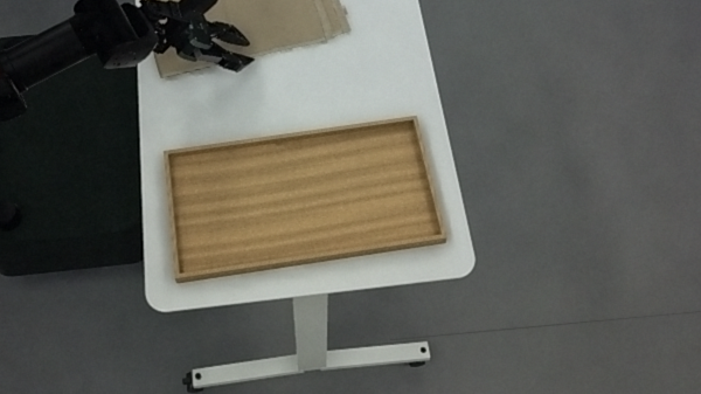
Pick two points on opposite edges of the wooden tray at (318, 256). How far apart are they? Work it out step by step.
Actual span ≈ 48.0 cm
Opposite edges: (175, 278), (442, 238)
Apparent span = √((442 − 175)² + (278 − 238)²) = 270 px
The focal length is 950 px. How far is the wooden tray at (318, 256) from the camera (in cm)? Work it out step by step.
Depth = focal length × actual span / apparent span = 950 × 48.0 / 270 = 168.9 cm
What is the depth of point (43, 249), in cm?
227.0
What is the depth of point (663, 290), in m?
2.517
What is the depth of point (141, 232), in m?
2.307
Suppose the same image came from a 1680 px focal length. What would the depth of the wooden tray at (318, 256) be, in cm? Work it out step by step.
Depth = focal length × actual span / apparent span = 1680 × 48.0 / 270 = 298.7 cm
